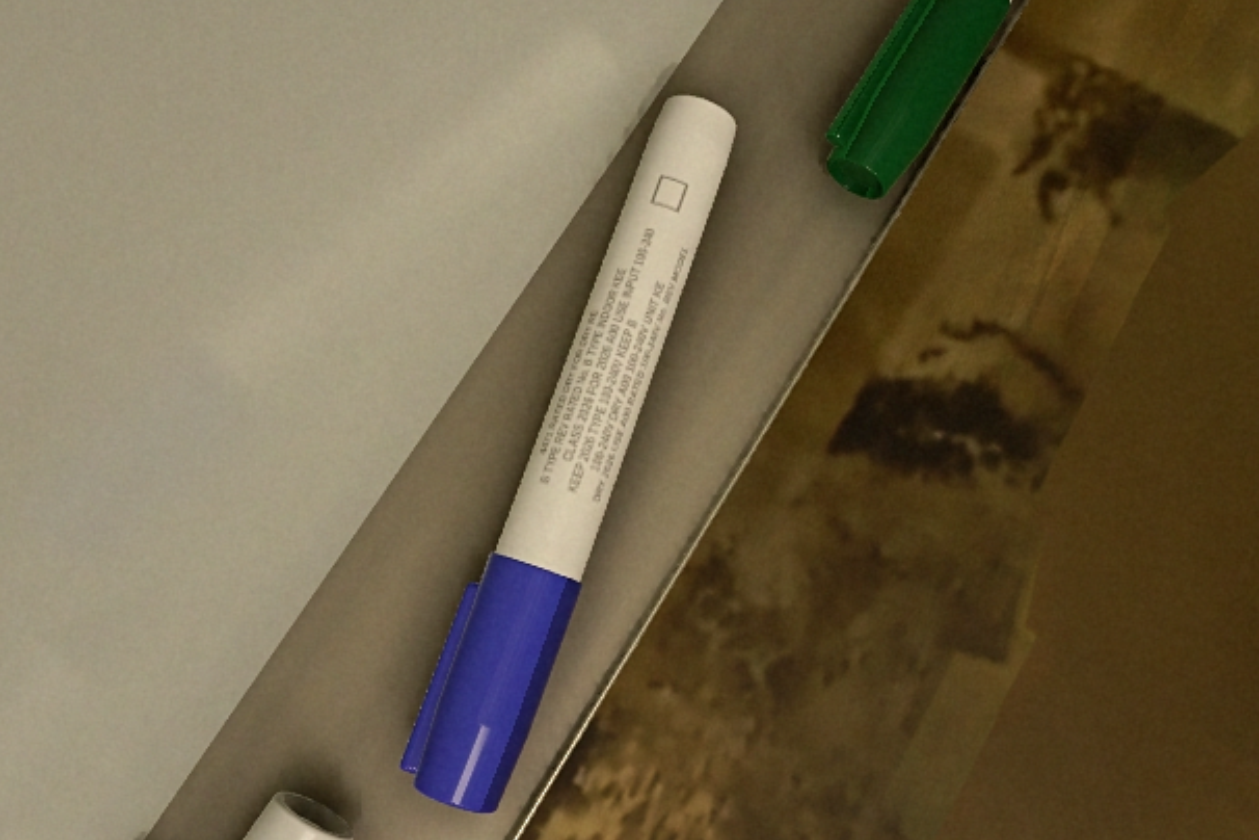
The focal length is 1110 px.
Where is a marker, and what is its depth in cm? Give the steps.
Location: (628, 290)
Edges: (537, 565), (706, 100)
Size in the image = sqrt((706 - 537)**2 + (565 - 100)**2) = 495 px
Real size ~ 9.4 cm
Distance = focal length * real size / size in the image = 1110 * 9.4 / 495 = 21.1 cm
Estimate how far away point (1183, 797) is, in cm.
97.9
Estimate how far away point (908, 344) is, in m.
1.07
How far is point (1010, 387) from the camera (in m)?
1.07
